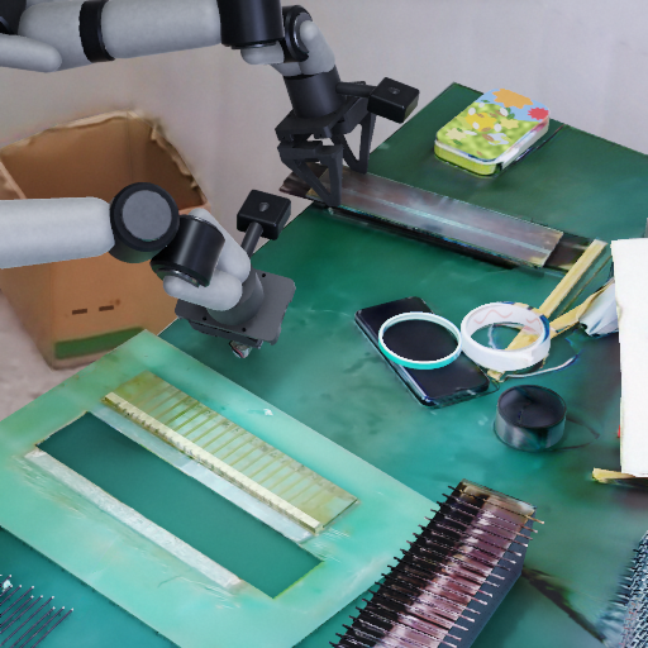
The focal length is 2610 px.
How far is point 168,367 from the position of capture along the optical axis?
253.9 centimetres

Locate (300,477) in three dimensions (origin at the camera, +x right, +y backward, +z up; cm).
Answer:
(-2.2, -241.4, -14.2)

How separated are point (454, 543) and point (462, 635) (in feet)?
0.264

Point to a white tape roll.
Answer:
(533,318)

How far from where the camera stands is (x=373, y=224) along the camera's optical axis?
2.752 metres

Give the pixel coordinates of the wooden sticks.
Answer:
[589,257]

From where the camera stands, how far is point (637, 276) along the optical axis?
8.498 ft

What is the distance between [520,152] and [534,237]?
0.175m

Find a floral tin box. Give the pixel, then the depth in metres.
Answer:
(479, 148), 2.834 metres

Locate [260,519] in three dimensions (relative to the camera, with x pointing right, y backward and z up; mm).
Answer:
(-58, -2372, -177)

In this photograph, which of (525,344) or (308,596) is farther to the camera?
(525,344)

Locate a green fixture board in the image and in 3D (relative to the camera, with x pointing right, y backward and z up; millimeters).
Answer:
[232, 463], at (-85, -2424, -130)

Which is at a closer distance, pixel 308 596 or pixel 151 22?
pixel 308 596

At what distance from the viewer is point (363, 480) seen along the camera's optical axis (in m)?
2.423

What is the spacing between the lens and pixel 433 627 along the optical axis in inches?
84.87

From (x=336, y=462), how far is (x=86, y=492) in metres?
0.235

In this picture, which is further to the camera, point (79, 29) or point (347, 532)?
point (79, 29)

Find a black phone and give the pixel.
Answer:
(424, 389)

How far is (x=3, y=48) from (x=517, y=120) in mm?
594

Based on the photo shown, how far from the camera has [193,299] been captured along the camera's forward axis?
7.840 feet

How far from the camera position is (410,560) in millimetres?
2219

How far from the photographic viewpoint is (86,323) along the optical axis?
3.694m

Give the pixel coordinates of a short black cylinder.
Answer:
[522, 413]
